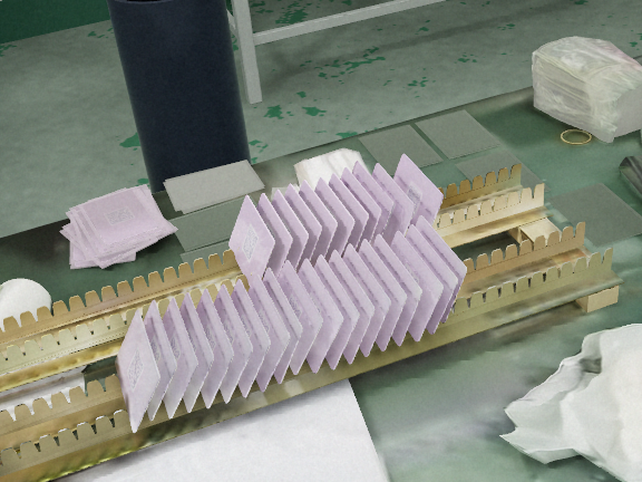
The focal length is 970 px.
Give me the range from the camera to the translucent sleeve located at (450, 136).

108.3 centimeters.

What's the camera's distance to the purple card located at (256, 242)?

83.9 centimeters.

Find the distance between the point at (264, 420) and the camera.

74.5 centimeters.

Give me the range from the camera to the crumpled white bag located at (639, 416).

69.6 centimeters.

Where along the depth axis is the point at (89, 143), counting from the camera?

274.1 centimeters.

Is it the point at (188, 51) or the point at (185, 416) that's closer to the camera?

The point at (185, 416).

